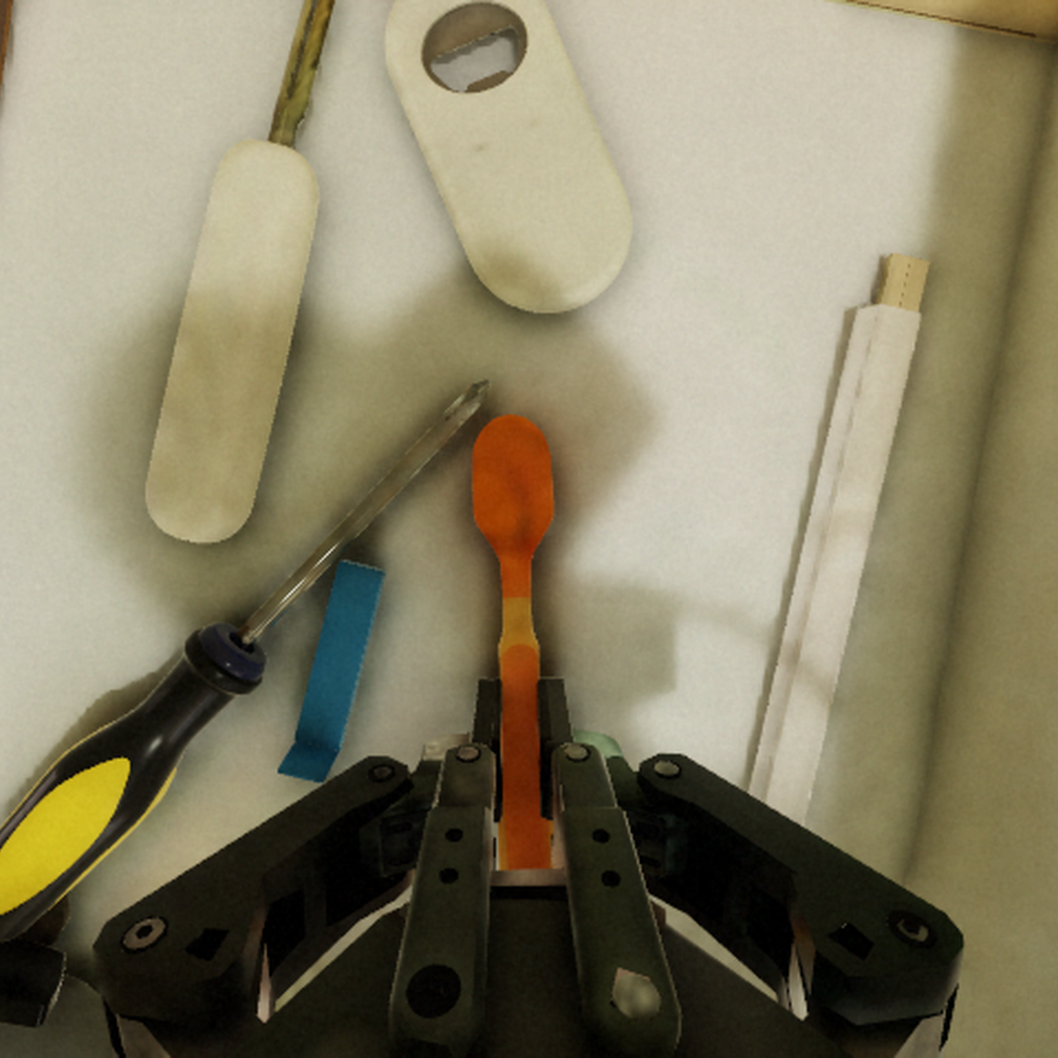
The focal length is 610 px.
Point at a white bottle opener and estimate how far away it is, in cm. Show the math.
Location: (510, 181)
Edge pixels: (434, 176), (590, 109)
Apparent size = sqrt((590 - 434)**2 + (176 - 109)**2) = 170 px
True size ~ 4.8 cm
Distance from the camera = focal length * true size / apparent size = 610 * 4.8 / 170 = 17.2 cm
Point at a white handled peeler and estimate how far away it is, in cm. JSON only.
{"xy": [265, 181], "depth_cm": 16.3}
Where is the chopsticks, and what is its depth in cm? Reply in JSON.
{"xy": [774, 774], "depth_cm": 18.1}
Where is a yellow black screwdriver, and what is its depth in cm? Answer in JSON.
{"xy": [27, 880], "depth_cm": 15.4}
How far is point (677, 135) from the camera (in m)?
0.184
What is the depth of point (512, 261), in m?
0.172
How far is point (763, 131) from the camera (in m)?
0.184
